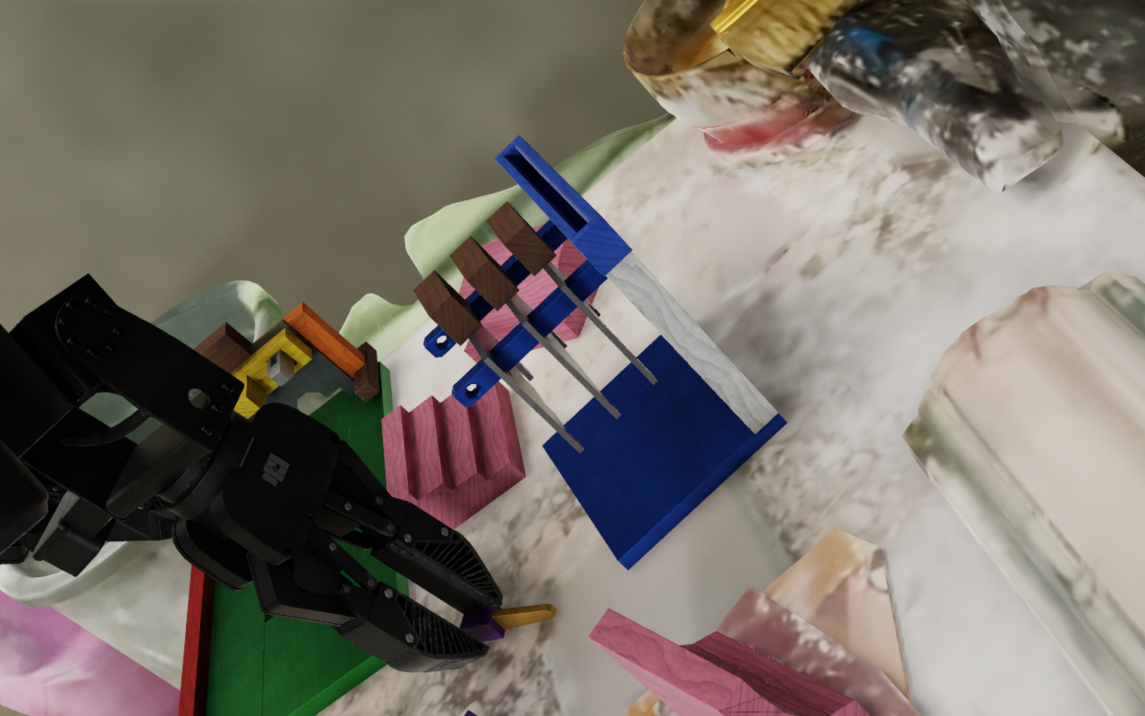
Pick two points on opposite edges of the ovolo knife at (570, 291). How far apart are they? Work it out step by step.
Actual size ≈ 11.5 cm
Opposite edges: (495, 212), (655, 382)
Apparent size = √((655 − 495)² + (382 − 212)²) = 233 px
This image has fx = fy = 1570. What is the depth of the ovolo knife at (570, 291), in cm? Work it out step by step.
Distance from the camera = focal length × actual size ÷ apparent size = 1570 × 11.5 ÷ 233 = 77.5 cm
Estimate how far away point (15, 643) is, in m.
2.102
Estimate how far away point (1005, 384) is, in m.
0.672
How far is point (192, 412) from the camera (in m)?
0.708
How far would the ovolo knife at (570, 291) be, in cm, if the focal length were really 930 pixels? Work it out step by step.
Distance from the camera = focal length × actual size ÷ apparent size = 930 × 11.5 ÷ 233 = 45.9 cm
